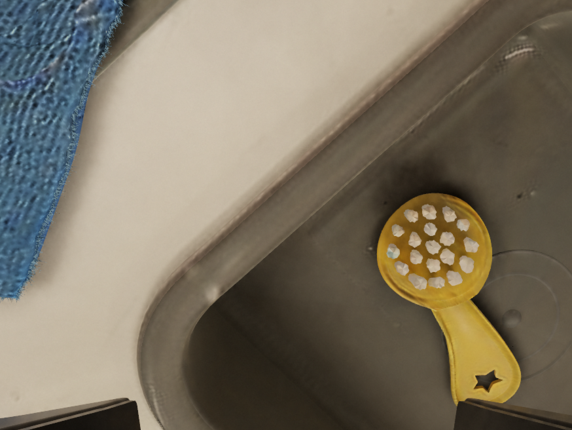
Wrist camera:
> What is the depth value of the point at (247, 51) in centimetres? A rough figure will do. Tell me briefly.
Roughly 17 centimeters from the viewpoint.
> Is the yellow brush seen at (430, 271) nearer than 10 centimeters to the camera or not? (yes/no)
no
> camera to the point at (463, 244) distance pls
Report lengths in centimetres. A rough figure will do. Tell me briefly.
25 centimeters from the camera.
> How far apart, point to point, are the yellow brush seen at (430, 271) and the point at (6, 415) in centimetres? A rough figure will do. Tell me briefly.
They're about 14 centimeters apart.
